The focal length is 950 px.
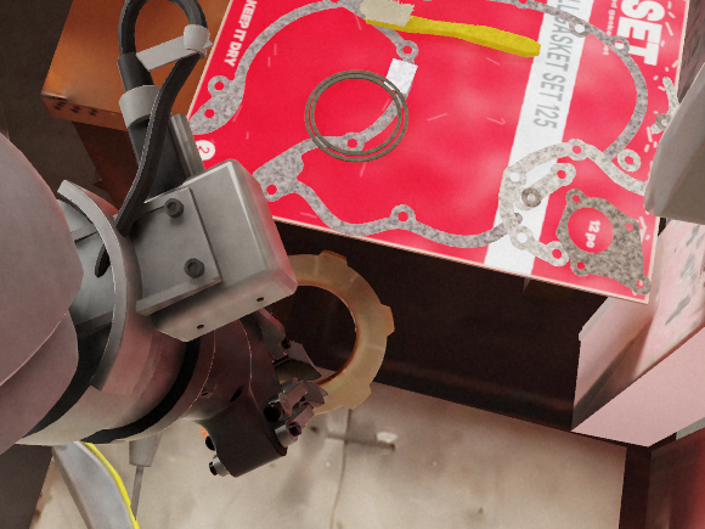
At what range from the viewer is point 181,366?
1.061ft

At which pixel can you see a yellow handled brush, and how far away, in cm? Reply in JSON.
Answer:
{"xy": [377, 16], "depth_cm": 62.0}

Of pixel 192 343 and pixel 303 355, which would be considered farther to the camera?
pixel 303 355

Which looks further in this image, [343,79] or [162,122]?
[343,79]

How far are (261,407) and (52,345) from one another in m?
0.168

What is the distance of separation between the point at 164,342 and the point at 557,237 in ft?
1.073

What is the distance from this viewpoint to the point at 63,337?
244 millimetres

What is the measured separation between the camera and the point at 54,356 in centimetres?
23.8

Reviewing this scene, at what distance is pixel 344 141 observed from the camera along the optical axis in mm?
597

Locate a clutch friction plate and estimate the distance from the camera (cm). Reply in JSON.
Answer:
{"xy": [355, 294], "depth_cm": 53.3}

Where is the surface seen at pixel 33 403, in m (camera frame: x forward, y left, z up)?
(0.233, 0.078, -0.034)

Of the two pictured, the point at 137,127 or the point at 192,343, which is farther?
the point at 192,343

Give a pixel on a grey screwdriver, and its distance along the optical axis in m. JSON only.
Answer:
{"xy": [142, 451], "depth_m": 0.594}

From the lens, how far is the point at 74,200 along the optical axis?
0.916 feet

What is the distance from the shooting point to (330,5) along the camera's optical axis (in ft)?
2.078

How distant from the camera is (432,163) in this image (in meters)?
0.593

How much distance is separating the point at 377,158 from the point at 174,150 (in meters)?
0.313

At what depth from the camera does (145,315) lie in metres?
0.275

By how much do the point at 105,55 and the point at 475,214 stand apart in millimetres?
263

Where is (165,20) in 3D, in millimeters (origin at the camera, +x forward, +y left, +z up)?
(633, 124, 162)
